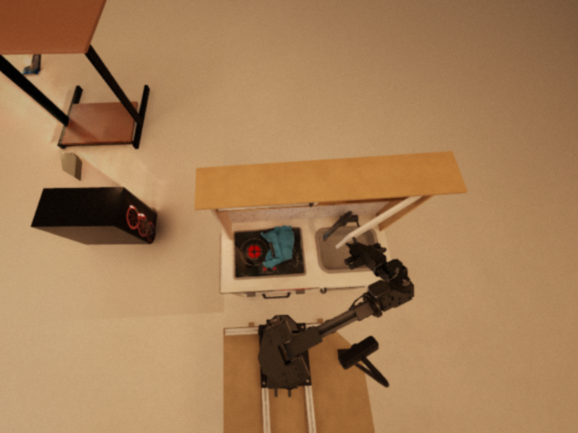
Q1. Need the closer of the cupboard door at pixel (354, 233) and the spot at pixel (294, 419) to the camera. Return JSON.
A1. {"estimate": "cupboard door at pixel (354, 233)"}

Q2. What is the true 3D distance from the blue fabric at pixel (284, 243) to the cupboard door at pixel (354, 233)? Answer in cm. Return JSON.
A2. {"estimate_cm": 41.2}

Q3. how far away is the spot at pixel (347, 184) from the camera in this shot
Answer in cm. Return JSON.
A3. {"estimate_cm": 61.0}

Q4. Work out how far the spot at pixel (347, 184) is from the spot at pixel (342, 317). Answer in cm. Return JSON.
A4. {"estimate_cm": 30.0}

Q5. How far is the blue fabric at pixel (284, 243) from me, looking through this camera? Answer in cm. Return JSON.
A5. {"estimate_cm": 95.3}

